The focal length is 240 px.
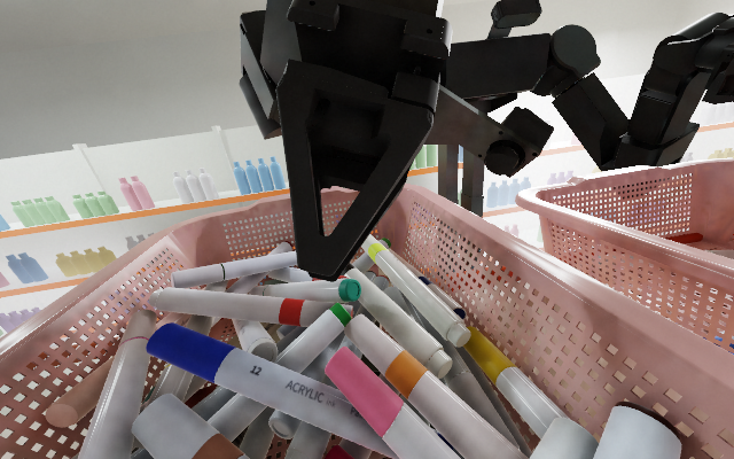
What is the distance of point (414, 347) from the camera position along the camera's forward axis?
4.60 inches

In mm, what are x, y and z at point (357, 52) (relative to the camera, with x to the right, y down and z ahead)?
(-4, -79, 104)

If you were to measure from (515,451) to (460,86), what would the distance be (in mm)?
671

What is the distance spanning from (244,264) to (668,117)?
79.6 cm

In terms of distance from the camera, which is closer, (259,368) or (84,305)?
(259,368)

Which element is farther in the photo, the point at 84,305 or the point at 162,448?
the point at 84,305

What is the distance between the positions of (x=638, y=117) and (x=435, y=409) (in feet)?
2.545

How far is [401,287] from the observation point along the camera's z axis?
159mm

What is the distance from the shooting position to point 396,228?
266 mm

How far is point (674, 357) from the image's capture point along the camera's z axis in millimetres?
69

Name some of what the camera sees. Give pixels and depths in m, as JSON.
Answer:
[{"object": "pink basket", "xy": [711, 184], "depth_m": 0.252}, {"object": "white marker", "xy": [229, 365], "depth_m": 0.093}]

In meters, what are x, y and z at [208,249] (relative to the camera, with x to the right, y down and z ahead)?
(-0.161, 0.020, 0.238)

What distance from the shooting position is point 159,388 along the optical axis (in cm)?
10.9

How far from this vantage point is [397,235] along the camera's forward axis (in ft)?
0.874

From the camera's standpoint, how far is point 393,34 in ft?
0.311

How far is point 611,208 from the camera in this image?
0.250m

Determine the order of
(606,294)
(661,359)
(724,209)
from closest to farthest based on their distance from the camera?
1. (661,359)
2. (606,294)
3. (724,209)

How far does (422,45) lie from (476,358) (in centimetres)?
14.8
